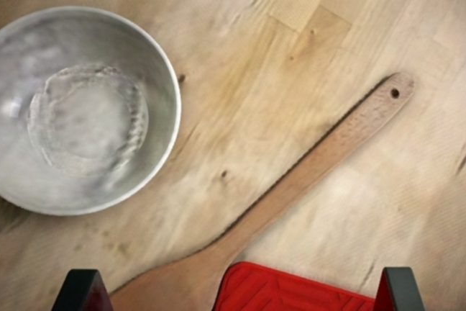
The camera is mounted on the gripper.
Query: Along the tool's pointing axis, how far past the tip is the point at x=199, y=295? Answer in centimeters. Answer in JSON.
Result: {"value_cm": 11.9}
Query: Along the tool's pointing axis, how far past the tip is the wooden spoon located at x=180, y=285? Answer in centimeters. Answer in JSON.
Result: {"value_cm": 12.4}
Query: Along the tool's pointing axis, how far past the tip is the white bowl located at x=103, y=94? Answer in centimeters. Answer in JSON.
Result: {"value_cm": 22.2}
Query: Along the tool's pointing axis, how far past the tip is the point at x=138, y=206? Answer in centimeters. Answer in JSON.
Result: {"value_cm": 16.7}
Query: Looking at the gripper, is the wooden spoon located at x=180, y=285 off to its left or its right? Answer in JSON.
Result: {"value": "left"}
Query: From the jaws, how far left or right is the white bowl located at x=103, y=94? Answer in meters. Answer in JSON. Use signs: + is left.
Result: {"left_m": 0.123}
